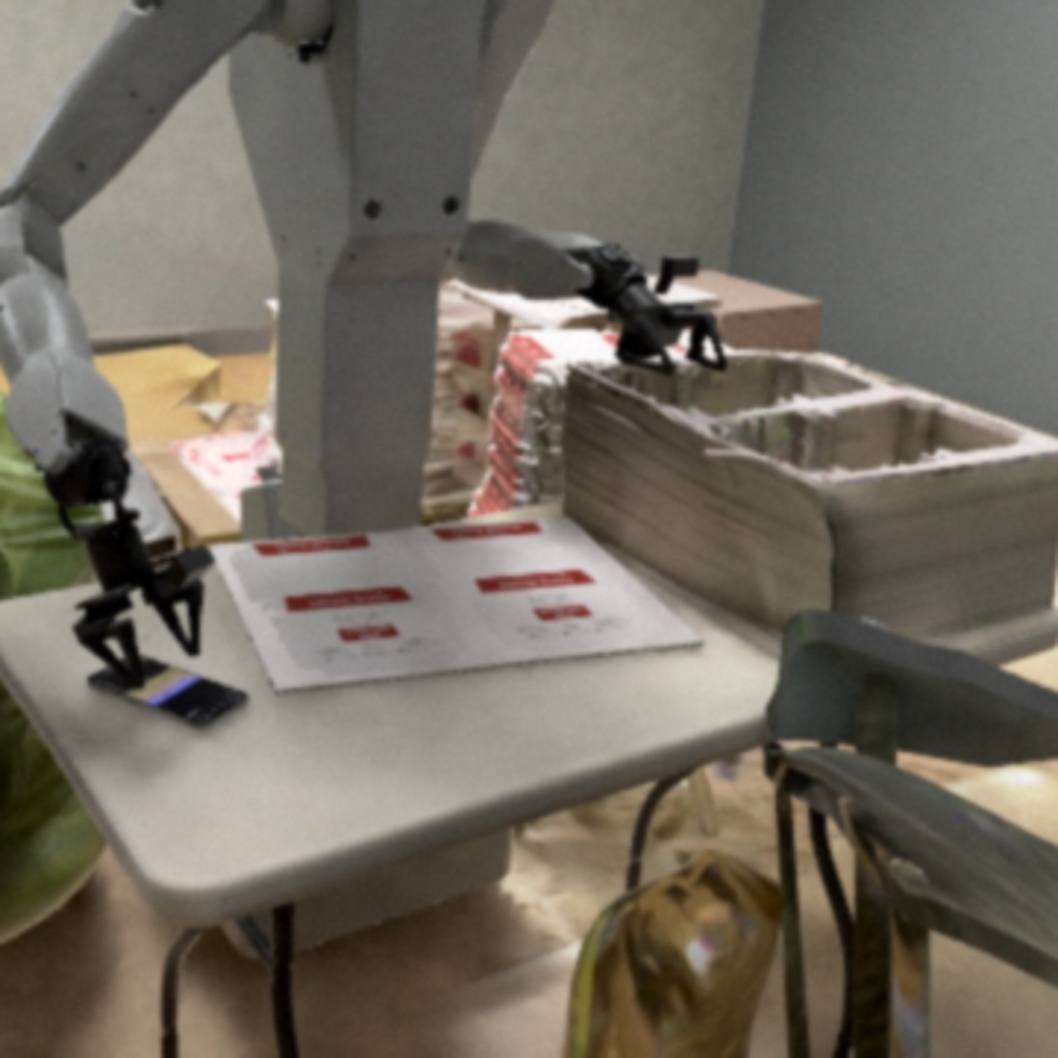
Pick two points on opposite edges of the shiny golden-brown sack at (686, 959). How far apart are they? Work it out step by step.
True size ≈ 18.1 cm
Edges: (582, 945), (769, 971)
Apparent size = √((769 - 582)² + (971 - 945)²) = 189 px
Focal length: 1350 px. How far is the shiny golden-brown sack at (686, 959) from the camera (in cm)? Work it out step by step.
Distance from the camera = focal length × true size / apparent size = 1350 × 18.1 / 189 = 129.3 cm
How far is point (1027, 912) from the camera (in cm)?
128.8
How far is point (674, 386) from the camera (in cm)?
196.6
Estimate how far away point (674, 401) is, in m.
1.97
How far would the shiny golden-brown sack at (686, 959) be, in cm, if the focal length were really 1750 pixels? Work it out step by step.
Distance from the camera = focal length × true size / apparent size = 1750 × 18.1 / 189 = 167.6 cm
